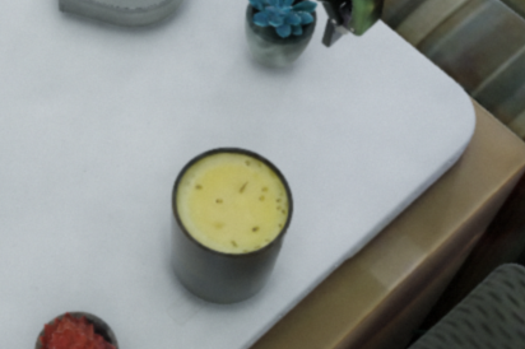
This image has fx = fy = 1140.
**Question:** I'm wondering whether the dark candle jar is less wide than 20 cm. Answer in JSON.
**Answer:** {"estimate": true}

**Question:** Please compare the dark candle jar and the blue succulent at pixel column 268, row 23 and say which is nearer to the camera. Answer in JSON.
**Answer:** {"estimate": "dark candle jar"}

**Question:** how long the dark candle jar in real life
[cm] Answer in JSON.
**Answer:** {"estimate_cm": 13}

